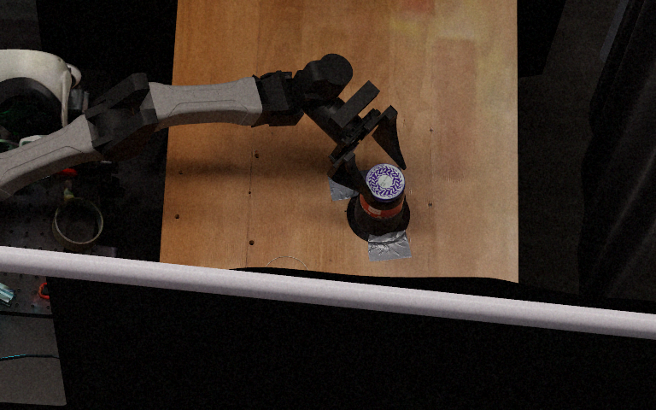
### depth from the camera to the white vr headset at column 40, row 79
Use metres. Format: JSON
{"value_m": 3.47}

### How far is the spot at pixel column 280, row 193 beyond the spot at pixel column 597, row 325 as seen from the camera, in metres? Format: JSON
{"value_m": 1.41}

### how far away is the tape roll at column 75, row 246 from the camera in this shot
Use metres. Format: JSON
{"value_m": 3.56}

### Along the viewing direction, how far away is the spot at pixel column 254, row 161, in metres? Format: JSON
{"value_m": 3.64}

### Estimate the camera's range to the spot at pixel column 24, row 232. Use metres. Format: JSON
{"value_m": 3.57}

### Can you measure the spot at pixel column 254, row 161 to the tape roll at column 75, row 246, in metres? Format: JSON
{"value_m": 0.34}

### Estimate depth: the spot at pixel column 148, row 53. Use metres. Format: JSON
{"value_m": 4.47}

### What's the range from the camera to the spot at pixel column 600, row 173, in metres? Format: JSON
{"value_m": 4.41}

